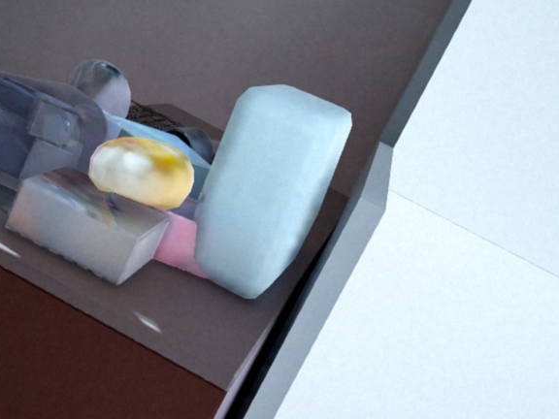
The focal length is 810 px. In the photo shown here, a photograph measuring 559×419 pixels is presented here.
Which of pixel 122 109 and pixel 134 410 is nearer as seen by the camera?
pixel 134 410

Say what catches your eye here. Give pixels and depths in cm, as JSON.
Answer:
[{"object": "large pale rounded block", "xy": [241, 224], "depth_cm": 84.0}, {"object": "yellow snack container", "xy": [134, 175], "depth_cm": 71.0}, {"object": "box", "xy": [88, 226], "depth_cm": 74.3}]

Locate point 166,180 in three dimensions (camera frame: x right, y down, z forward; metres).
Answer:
(-0.099, -0.025, 0.711)

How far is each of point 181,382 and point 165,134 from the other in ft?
1.51

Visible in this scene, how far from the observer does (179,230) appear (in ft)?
2.81

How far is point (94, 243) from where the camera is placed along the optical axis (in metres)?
0.75

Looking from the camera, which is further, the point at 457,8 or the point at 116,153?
the point at 457,8

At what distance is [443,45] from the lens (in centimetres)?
153.9

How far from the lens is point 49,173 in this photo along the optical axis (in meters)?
0.79

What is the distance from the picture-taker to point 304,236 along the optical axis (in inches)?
37.87

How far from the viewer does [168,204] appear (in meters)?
0.73

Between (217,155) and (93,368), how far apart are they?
25.1 centimetres

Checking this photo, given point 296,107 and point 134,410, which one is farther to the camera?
point 296,107

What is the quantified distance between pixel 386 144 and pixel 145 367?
3.189 feet

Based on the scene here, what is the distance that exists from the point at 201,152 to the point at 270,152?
1.424ft

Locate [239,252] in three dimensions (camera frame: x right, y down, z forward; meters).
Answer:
(-0.042, 0.045, 0.850)

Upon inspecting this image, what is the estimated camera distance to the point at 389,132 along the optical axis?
1.58m

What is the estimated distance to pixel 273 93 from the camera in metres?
0.83
